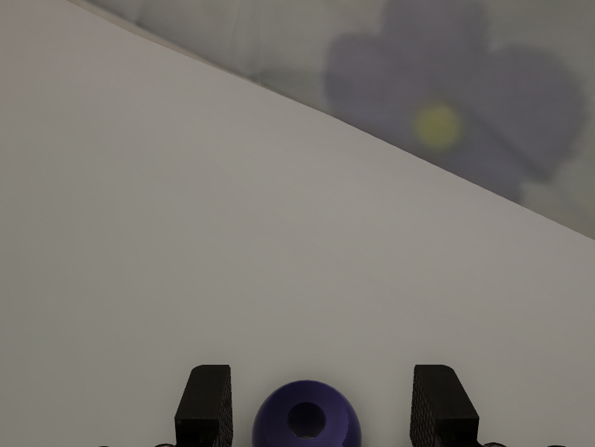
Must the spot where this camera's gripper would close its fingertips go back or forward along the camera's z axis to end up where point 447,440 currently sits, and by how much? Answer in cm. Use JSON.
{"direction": "back", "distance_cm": 1.7}

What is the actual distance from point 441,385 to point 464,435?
0.012 metres

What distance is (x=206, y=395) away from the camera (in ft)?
0.326

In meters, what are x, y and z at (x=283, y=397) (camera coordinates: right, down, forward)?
(-0.003, 0.044, 0.132)

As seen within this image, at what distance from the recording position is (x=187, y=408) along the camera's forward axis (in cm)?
9.5

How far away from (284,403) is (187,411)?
1.63 inches

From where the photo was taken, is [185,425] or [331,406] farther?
[331,406]

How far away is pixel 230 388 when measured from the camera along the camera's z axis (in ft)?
0.359

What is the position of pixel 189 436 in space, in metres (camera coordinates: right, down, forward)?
(-0.019, 0.038, 0.092)

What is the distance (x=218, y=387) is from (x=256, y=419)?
0.117ft

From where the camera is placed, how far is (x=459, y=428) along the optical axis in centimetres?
9.3

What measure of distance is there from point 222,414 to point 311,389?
0.133ft

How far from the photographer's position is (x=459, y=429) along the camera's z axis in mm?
93

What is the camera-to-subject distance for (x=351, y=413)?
0.428ft

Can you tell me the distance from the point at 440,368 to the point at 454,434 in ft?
0.057

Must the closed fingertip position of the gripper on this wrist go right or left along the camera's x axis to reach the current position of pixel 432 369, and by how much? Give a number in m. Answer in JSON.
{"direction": "right", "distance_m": 0.023}

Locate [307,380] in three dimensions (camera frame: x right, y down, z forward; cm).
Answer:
(0.3, 4.1, 13.6)

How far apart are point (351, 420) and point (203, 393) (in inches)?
1.79

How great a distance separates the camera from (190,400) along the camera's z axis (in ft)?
0.320

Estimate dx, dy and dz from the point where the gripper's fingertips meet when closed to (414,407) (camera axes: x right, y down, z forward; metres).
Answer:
(0.019, -0.001, 0.001)

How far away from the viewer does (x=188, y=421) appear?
3.65 inches

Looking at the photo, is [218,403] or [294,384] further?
[294,384]

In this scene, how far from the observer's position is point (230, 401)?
0.109 metres

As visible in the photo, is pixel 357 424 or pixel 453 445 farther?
pixel 357 424

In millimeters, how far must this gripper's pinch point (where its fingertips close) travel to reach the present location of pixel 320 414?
25
